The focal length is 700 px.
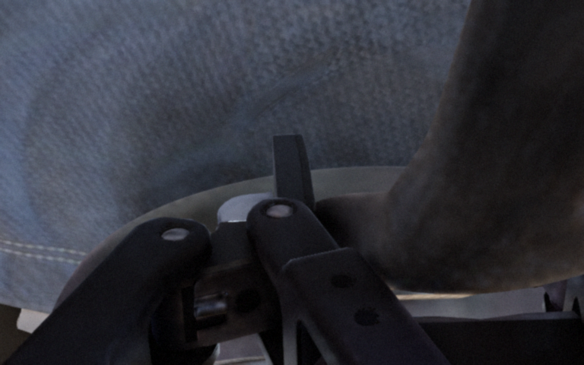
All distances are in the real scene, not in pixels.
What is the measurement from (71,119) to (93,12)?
0.203 ft

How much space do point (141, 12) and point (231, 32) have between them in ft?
0.11

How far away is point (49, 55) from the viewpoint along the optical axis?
0.28 m

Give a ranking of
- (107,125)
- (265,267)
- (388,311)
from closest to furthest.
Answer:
(388,311) → (265,267) → (107,125)

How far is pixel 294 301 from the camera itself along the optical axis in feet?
0.33

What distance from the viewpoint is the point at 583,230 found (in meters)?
0.05

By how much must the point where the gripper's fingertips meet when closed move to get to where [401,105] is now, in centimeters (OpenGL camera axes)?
(2.1, 2.8, -12.0)

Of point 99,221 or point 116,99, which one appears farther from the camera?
point 99,221

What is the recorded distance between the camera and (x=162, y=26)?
271 mm

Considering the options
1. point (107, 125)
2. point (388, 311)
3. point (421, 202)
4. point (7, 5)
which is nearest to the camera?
point (421, 202)

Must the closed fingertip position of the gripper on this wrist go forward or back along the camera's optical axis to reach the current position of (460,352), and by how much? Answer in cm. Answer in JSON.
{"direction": "back", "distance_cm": 8.0}

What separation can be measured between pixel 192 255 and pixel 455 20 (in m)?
0.18

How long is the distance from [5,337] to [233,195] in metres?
0.31

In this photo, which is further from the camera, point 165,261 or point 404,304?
point 404,304

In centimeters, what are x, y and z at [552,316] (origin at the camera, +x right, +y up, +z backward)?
(3.8, -1.9, -10.1)

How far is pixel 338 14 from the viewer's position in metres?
0.26

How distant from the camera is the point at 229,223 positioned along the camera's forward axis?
13.2cm

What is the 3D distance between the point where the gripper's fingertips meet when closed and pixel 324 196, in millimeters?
44

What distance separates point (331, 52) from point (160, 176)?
4.24 inches

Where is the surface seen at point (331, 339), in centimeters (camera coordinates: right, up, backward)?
(0.5, -1.9, -8.7)

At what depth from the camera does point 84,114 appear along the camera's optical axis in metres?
0.31

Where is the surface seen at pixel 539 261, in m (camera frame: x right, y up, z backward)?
(0.022, -0.007, -0.062)

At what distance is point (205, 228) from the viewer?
0.12 m

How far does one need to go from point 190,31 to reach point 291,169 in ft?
0.47

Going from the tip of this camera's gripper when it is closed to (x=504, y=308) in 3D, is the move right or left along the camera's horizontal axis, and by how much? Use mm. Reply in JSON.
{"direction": "right", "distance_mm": 34}

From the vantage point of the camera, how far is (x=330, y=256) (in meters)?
0.10

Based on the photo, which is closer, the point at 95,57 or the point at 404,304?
the point at 404,304
